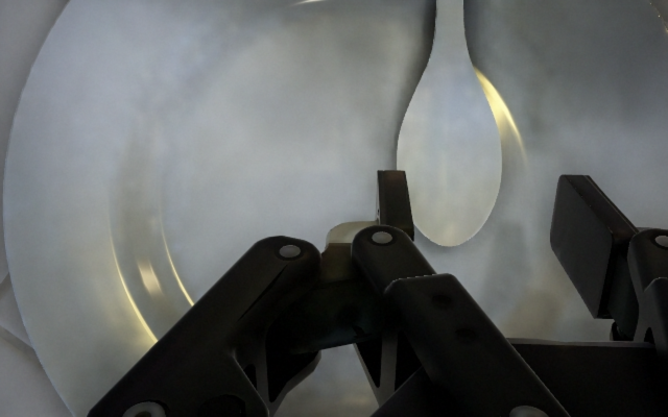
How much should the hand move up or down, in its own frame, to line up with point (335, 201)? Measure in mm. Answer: Shift 12mm down.
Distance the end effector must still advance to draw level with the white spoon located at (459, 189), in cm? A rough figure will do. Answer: Estimated 3cm.
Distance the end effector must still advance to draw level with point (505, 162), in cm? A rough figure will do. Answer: Estimated 3cm.
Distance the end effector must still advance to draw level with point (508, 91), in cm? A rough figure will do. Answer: Estimated 4cm.
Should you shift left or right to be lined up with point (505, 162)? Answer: Confirmed: right.
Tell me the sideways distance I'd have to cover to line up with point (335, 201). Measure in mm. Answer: Just about 39mm to the left.
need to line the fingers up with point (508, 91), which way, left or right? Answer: Right!
